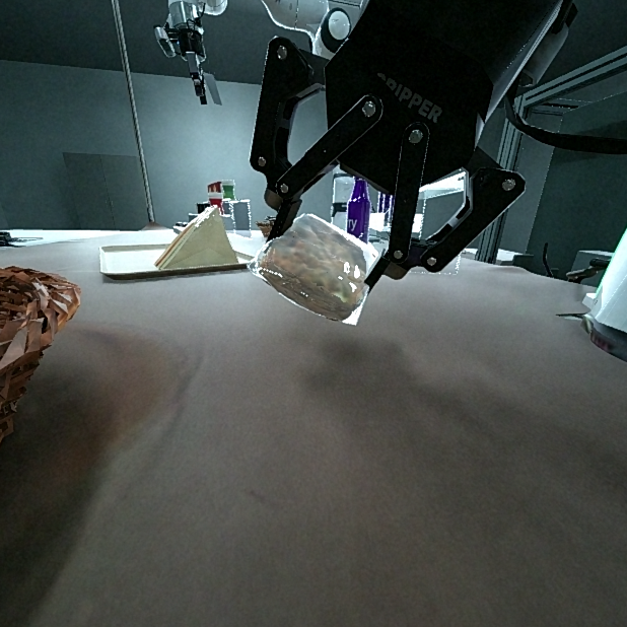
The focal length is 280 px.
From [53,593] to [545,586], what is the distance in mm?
141

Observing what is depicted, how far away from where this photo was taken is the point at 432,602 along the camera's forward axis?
77 mm

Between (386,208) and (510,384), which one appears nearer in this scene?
(510,384)

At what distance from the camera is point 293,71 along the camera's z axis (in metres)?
0.13

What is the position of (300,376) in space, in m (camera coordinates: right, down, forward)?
(-0.008, 0.042, 0.184)

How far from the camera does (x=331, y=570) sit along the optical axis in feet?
0.28

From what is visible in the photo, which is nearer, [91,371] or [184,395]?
[184,395]

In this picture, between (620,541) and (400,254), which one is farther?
(400,254)

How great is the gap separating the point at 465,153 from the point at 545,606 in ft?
0.55

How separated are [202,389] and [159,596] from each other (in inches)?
3.95

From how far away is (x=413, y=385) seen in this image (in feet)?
0.58

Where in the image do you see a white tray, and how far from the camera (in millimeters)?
(121, 267), 508 millimeters

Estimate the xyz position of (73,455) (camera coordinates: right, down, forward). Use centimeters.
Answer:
(-10.5, 6.2, 12.2)

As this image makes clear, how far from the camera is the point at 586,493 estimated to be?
10.9cm

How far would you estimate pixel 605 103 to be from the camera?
32.53 inches

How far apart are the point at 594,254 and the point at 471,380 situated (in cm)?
96.7

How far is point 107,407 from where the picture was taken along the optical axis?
0.498ft

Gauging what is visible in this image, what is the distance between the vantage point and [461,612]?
75 mm
